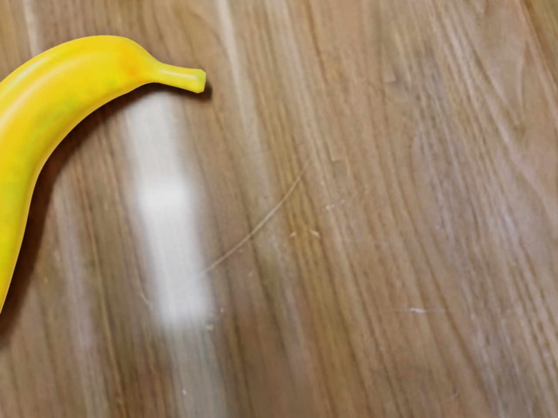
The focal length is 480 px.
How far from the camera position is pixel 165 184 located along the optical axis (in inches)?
10.17

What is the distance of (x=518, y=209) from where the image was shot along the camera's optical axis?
0.27m

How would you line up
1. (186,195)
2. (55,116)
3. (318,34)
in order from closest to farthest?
1. (55,116)
2. (186,195)
3. (318,34)

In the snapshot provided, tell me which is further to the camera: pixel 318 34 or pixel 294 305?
pixel 318 34

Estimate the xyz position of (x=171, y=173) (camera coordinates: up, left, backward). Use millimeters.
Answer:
(19, 58, -259)

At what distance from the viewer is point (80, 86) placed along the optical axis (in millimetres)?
236

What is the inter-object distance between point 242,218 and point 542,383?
17.9cm

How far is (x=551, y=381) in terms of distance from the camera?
252mm

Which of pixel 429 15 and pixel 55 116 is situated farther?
pixel 429 15

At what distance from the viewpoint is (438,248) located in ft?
0.85

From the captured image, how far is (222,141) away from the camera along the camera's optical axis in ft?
0.87

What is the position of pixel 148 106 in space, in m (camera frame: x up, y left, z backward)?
(0.056, 0.072, -0.265)

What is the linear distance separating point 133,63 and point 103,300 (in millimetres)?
122

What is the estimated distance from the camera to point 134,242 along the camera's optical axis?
0.827 ft

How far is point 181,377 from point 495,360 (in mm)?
163

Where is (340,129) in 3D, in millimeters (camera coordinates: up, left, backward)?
(45, -34, -269)

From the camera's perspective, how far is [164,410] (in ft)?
0.78

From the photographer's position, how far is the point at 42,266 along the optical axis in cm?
24.7

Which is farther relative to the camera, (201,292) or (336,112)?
(336,112)

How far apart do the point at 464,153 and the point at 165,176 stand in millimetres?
166

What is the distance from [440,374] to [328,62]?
0.592ft

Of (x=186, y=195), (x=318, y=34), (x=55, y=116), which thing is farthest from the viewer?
(x=318, y=34)

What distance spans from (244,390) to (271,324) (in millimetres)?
35
